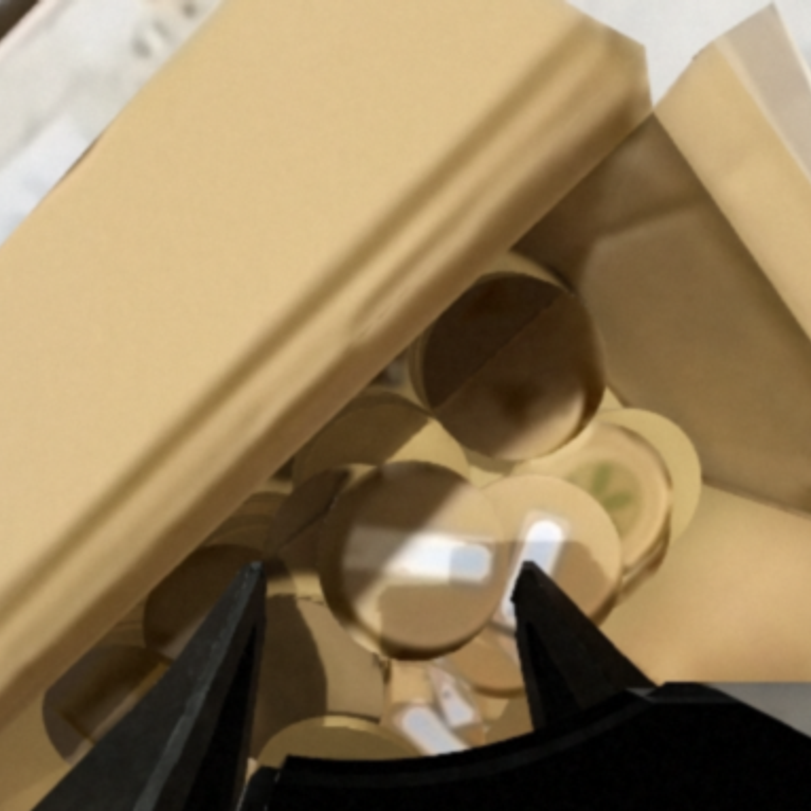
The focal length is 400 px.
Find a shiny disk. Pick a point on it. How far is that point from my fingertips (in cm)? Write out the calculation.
Where the fingertips would meet: at (389, 579), depth: about 11.0 cm
Shiny disk: at (405, 560), depth: about 11.4 cm
Forward = object depth - fingertip depth = 11.4 - 11.0 = 0.4 cm
Right of the fingertips: about 0.5 cm
Down from the fingertips: about -0.3 cm
Straight-line distance = sqrt(forward^2 + right^2 + down^2) = sqrt(0.4^2 + 0.5^2 + (-0.3)^2) = 0.7 cm
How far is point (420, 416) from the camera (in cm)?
12.5
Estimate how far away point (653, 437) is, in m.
0.131
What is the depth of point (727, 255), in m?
0.079
